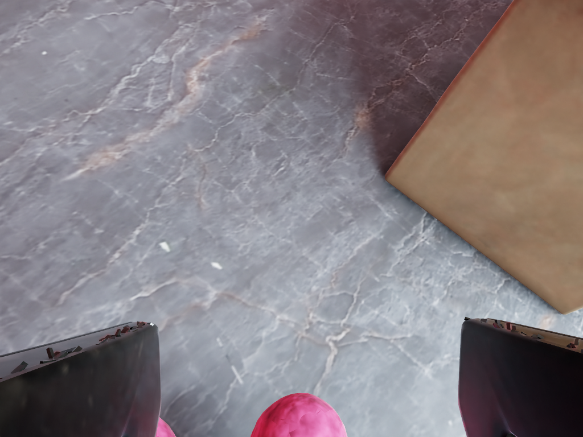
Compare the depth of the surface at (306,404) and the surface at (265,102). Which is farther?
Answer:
surface at (265,102)
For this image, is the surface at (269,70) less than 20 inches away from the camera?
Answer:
yep
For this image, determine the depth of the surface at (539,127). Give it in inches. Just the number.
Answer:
8.5
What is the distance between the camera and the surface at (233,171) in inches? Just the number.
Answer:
11.5
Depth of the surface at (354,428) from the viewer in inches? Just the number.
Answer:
9.4
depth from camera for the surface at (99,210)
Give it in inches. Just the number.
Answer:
10.4
